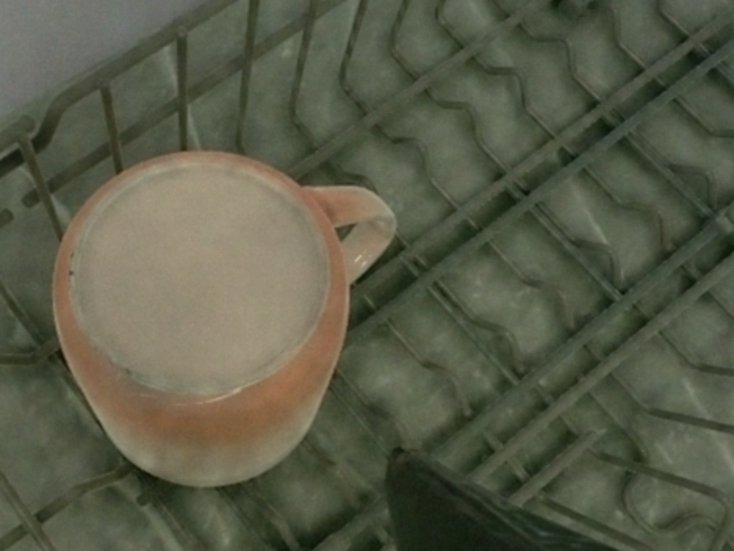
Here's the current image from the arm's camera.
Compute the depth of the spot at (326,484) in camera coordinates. approximately 27.4 centimetres
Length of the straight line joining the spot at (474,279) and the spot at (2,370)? approximately 19.9 centimetres
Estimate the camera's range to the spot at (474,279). approximately 32.2 centimetres
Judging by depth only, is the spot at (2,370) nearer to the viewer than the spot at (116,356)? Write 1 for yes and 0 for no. 0
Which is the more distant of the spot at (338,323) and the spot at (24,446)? the spot at (24,446)
